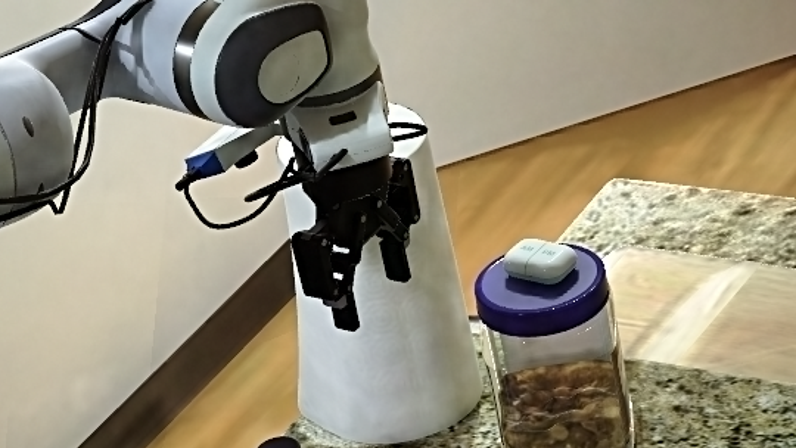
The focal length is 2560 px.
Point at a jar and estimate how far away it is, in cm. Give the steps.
Position in the image: (580, 403)
Opposite edges: (493, 400), (626, 373)
Span in pixels = √((626 − 493)² + (400 − 373)²) = 136 px
True span ≈ 11.6 cm
Depth = focal length × true span / span in pixels = 2560 × 11.6 / 136 = 218.4 cm
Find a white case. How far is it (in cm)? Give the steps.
Position in the image: (526, 261)
Opposite edges: (505, 254), (573, 268)
Span in pixels = √((573 − 505)² + (268 − 254)²) = 69 px
True span ≈ 6.0 cm
Depth = focal length × true span / span in pixels = 2560 × 6.0 / 69 = 222.6 cm
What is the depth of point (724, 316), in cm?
256.2
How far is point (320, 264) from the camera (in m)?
2.038
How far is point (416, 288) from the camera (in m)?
2.244
